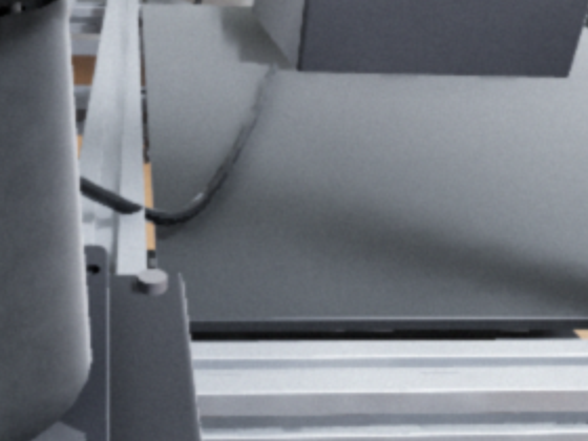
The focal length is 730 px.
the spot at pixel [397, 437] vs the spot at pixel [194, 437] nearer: spot at pixel [194, 437]
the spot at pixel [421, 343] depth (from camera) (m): 0.277
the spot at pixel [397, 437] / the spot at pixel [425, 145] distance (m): 0.243
